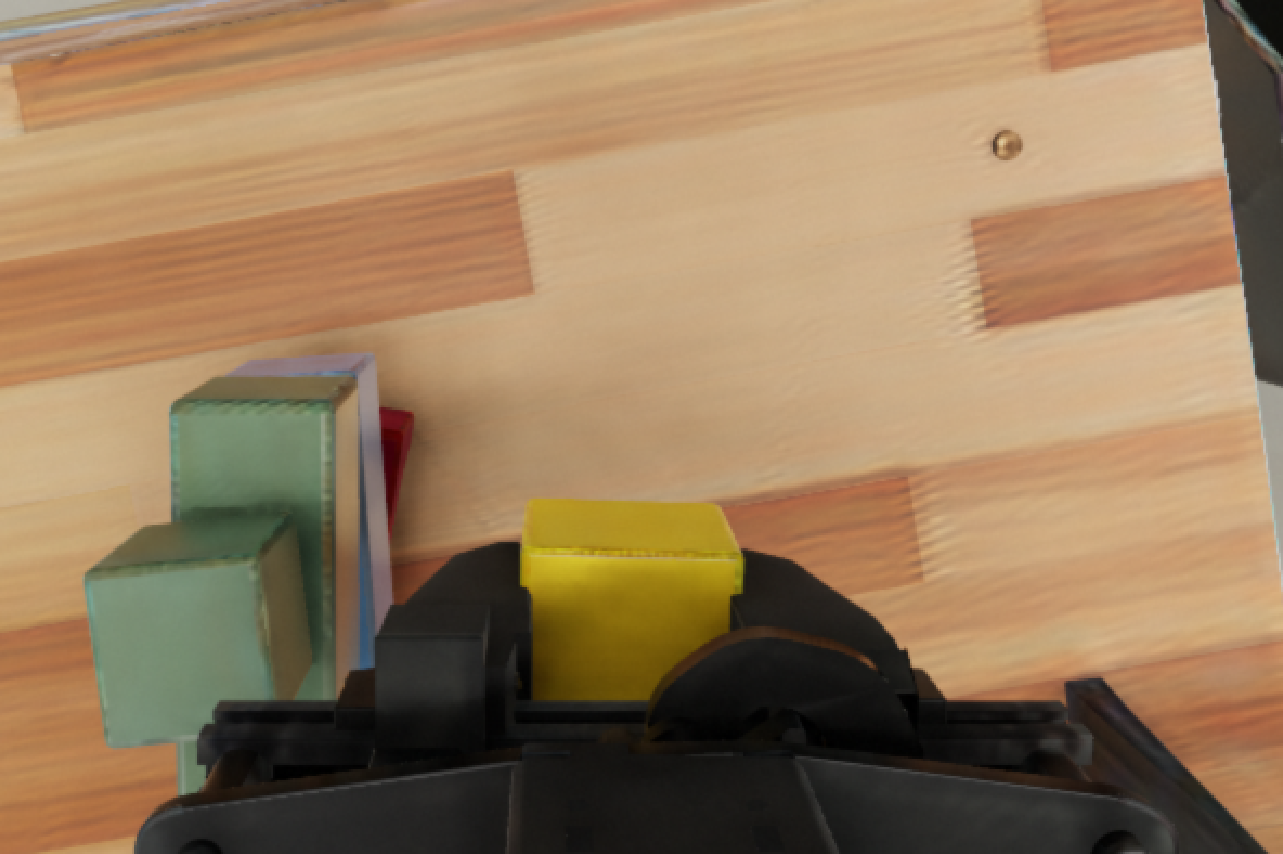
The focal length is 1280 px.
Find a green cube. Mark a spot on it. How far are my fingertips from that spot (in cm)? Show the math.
Where the fingertips would meet: pixel (621, 621), depth ≈ 19.2 cm
Green cube: pixel (200, 618), depth ≈ 20.3 cm
Forward = object depth − fingertip depth = 20.3 − 19.2 = 1.1 cm
Right of the fingertips ≈ -6.6 cm
Down from the fingertips ≈ 0.3 cm
Distance = √(forward² + right² + down²) = √(1.1² + (-6.6)² + 0.3²) = 6.7 cm
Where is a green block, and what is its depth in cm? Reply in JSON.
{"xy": [278, 438], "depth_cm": 23.1}
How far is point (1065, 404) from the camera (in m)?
0.32
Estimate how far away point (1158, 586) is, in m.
0.32
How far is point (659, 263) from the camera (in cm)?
31.7
